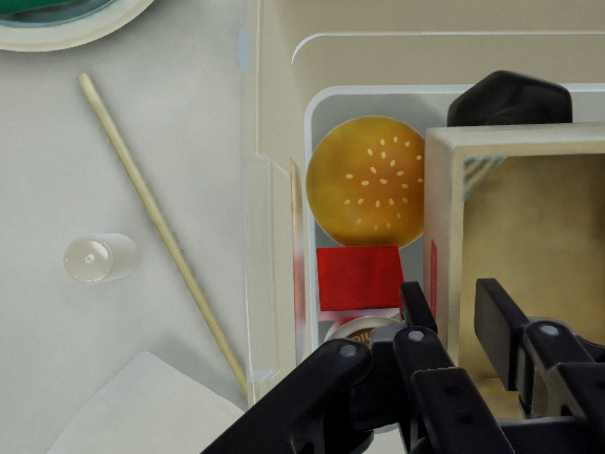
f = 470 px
Q: distance between the translucent cylinder near (78,256) and the red block near (378,276)?
Options: 13.3 cm | 7.2 cm
=> 13.3 cm
What's the camera depth reading for the red block near (378,276)?
Options: 21.6 cm | 46.6 cm | 100.4 cm
=> 21.6 cm
Give me the range from the camera to the black toy near (514,93).
Options: 2.1 cm | 4.4 cm | 19.6 cm | 9.3 cm
=> 19.6 cm
Is distance camera to the wooden stick near (130,170) smaller than 60 cm?
Options: No | Yes
=> Yes
Say the depth of the translucent cylinder near (78,256).
Options: 7.9 cm | 4.8 cm | 13.0 cm | 21.4 cm
=> 21.4 cm
What distance is the surface at (150,210) from the camera at?
Options: 24.2 cm | 43.7 cm
=> 24.2 cm
What's the distance between the surface at (553,295) and the surface at (510,108)?
Options: 9.2 cm | 17.8 cm | 4.7 cm
=> 9.2 cm
